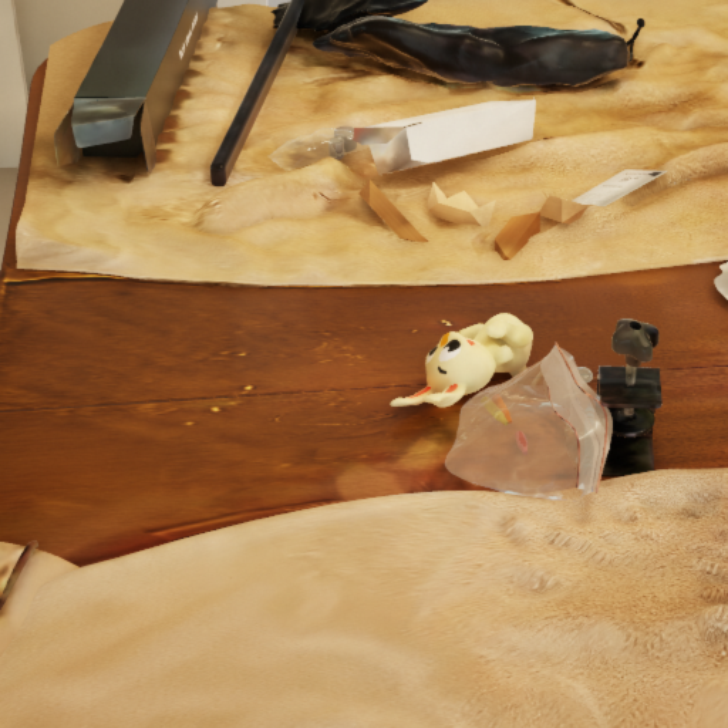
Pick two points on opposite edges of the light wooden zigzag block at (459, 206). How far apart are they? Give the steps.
True size ≈ 3.2 cm
Endpoints: (455, 223), (464, 190)
Size in pixels = √((464 - 455)² + (223 - 190)²) = 34 px
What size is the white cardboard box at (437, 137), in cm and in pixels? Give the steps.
True size ≈ 17.2 cm
Endpoints: (371, 151), (534, 118)
Size in pixels = √((534 - 371)² + (151 - 118)²) = 166 px
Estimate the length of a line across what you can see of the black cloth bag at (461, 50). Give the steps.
True size ≈ 35.1 cm
Endpoints: (321, 49), (632, 53)
Size in pixels = √((632 - 321)² + (53 - 49)²) = 311 px
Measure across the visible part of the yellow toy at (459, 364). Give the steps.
True size ≈ 5.4 cm
Endpoints: (445, 334), (472, 392)
Size in pixels = √((472 - 445)² + (392 - 334)²) = 64 px
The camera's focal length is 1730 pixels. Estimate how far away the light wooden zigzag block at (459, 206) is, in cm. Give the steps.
Distance from the camera = focal length × true size / size in pixels = 1730 × 3.2 / 34 = 162.8 cm
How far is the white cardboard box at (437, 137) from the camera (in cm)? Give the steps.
Distance from the camera = focal length × true size / size in pixels = 1730 × 17.2 / 166 = 179.3 cm
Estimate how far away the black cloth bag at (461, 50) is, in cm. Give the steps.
Distance from the camera = focal length × true size / size in pixels = 1730 × 35.1 / 311 = 195.3 cm
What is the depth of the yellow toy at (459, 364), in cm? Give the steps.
Distance from the camera = focal length × true size / size in pixels = 1730 × 5.4 / 64 = 146.0 cm
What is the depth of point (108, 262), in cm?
162.7
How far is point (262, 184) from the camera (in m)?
1.682
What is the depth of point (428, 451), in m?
1.397
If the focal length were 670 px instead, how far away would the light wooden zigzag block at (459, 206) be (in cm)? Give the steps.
Distance from the camera = focal length × true size / size in pixels = 670 × 3.2 / 34 = 63.1 cm
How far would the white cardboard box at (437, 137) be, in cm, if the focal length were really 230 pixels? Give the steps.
Distance from the camera = focal length × true size / size in pixels = 230 × 17.2 / 166 = 23.8 cm
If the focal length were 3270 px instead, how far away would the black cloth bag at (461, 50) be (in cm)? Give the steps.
Distance from the camera = focal length × true size / size in pixels = 3270 × 35.1 / 311 = 369.1 cm
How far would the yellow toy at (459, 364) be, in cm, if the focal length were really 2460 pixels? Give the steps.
Distance from the camera = focal length × true size / size in pixels = 2460 × 5.4 / 64 = 207.6 cm
